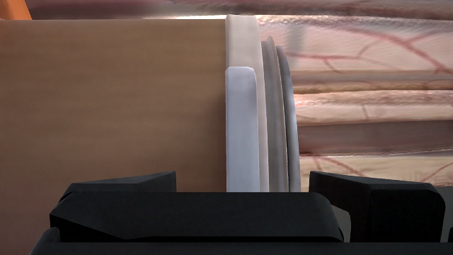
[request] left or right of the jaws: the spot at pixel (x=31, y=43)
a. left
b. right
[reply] a. left
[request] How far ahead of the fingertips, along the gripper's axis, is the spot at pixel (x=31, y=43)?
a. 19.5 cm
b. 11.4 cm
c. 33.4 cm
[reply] b. 11.4 cm
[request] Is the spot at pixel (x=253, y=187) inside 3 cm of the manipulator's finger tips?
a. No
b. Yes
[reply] b. Yes
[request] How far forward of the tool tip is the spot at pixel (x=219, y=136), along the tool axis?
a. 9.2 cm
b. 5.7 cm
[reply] b. 5.7 cm
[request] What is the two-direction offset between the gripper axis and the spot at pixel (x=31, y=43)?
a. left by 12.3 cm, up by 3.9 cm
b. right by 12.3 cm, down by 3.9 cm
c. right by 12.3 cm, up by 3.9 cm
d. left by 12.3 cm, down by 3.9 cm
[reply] a. left by 12.3 cm, up by 3.9 cm
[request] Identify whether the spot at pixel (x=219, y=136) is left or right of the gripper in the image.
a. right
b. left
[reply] b. left
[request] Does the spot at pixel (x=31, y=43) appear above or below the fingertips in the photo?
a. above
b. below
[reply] a. above
